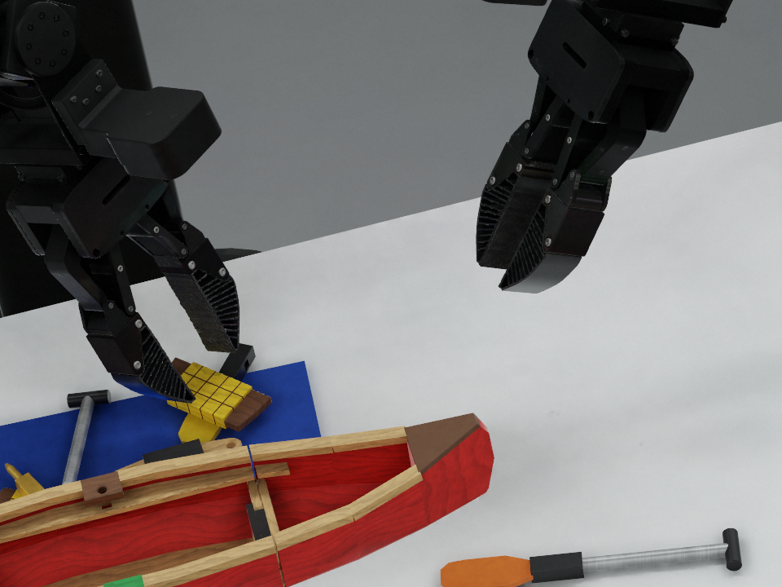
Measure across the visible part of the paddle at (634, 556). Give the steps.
Actual size ≈ 17.2 cm
Edge pixels: (440, 570), (740, 549)
Size in the image = √((740 - 440)² + (570 - 549)²) = 301 px
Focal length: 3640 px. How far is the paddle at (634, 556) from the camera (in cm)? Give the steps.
Depth = focal length × actual size / size in the image = 3640 × 17.2 / 301 = 208.0 cm
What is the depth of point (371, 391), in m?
2.229
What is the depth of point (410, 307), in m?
2.279
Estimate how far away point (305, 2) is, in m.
3.762
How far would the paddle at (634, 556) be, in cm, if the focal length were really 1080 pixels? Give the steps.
Depth = focal length × actual size / size in the image = 1080 × 17.2 / 301 = 61.7 cm
